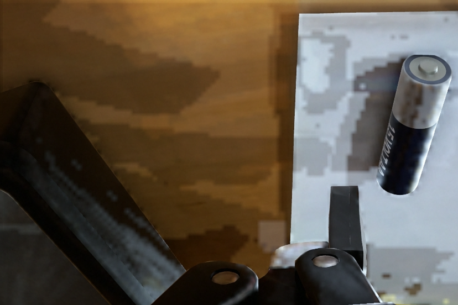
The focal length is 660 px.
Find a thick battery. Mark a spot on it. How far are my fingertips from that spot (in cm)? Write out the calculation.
Where the fingertips would meet: pixel (417, 220), depth ≈ 16.7 cm
Thick battery: pixel (420, 84), depth ≈ 18.1 cm
Ahead = object depth − fingertip depth = 18.1 − 16.7 = 1.4 cm
Right of the fingertips ≈ 0.3 cm
Down from the fingertips ≈ -3.6 cm
Distance = √(ahead² + right² + down²) = √(1.4² + 0.3² + (-3.6)²) = 3.9 cm
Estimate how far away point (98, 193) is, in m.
0.20
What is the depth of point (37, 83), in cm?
19.6
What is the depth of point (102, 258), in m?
0.18
